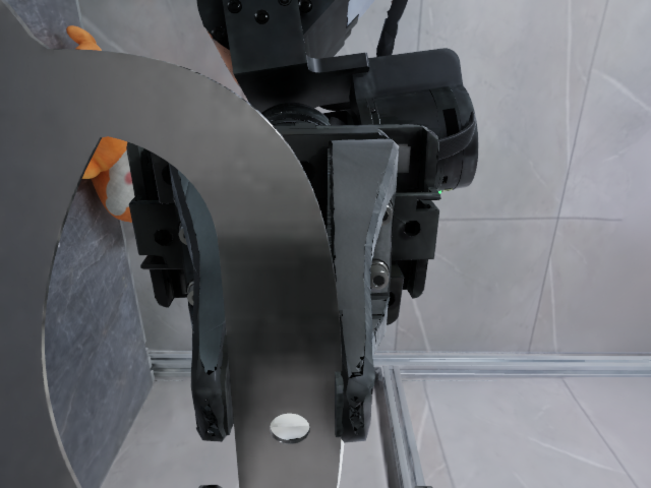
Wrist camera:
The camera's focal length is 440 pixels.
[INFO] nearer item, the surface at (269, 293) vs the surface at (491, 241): the surface at (269, 293)
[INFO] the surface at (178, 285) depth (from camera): 17 cm
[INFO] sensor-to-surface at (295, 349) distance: 7 cm
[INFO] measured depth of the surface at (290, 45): 20 cm
